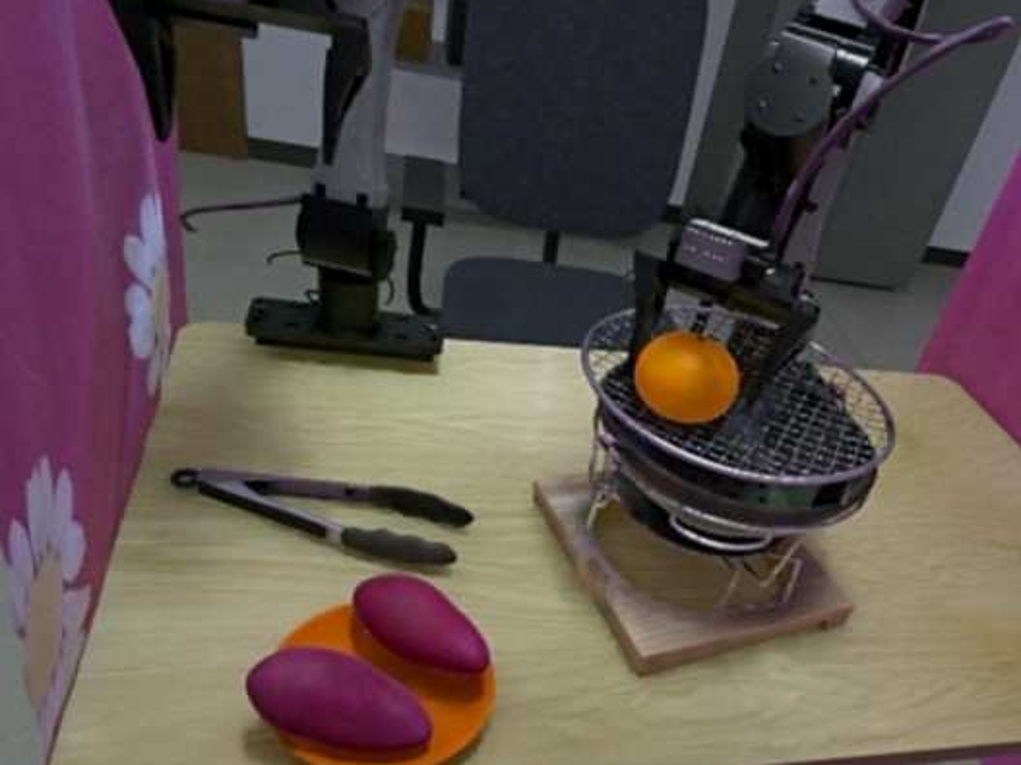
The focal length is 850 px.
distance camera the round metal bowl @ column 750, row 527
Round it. 61 cm.
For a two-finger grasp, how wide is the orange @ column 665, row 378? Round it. 7 cm.
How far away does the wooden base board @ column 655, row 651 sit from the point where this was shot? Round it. 65 cm.
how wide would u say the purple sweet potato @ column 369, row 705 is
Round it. 6 cm.
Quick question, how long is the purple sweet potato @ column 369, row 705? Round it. 12 cm.
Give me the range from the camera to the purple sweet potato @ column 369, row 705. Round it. 53 cm.
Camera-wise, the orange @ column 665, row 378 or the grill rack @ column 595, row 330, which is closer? The orange.
